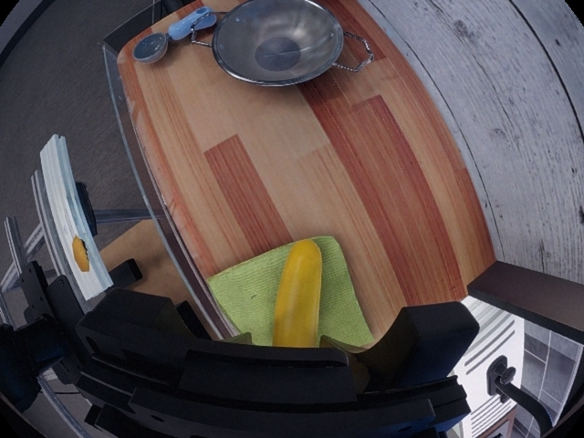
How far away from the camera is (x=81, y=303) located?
0.622 ft

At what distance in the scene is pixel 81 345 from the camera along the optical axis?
0.603 ft

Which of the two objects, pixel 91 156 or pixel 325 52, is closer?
pixel 325 52

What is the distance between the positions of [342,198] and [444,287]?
0.124 metres

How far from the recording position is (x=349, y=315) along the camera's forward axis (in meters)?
0.166

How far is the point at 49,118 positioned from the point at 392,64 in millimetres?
1416

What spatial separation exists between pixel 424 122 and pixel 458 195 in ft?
0.226

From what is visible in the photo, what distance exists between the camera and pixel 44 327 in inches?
6.17

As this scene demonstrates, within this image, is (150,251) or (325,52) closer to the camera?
(325,52)

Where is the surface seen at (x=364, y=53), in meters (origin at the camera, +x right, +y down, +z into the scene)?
(0.062, -0.143, 0.167)

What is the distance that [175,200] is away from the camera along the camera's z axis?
0.566 ft

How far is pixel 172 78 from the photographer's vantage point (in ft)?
0.549

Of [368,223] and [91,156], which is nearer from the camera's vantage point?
[368,223]

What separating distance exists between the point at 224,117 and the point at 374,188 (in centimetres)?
12.7

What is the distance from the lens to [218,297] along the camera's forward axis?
0.535ft

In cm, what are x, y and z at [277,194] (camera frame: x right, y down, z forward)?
(-1.0, -1.7, 17.3)

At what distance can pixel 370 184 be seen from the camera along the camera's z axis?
0.172m

